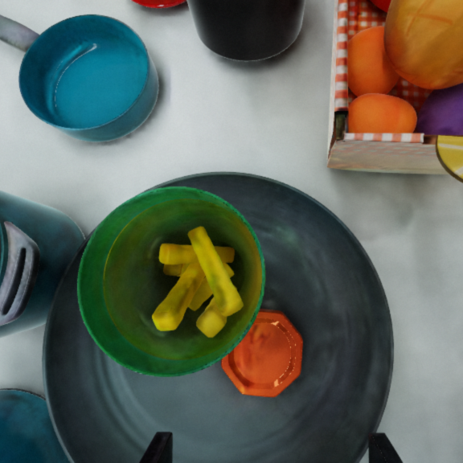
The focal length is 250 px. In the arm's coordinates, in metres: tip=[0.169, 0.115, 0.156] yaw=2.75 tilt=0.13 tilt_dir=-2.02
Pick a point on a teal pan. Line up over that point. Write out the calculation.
Teal pan: pixel (81, 66)
Where the gripper would land: (267, 371)
Gap right in the image ≈ -0.183 m
Gap up in the image ≈ 0.279 m
Image right, in the arm's axes = (cos(yaw), sin(yaw)) = (cos(2.75), sin(2.75)) = (-0.924, 0.382)
Image up, in the arm's axes = (-sin(yaw), cos(yaw)) = (-0.382, -0.924)
Move = gap right × image right + gap up × image up = -0.183 × (-0.924, 0.382) + 0.279 × (-0.382, -0.924) = (0.063, -0.328) m
New position = tip + move = (0.169, 0.115) + (0.063, -0.328) = (0.232, -0.213) m
Length of the move = √(0.063² + (-0.328)²) = 0.334 m
Lined up before moving (within 0.02 m)? 0.334 ≥ 0.02, so no
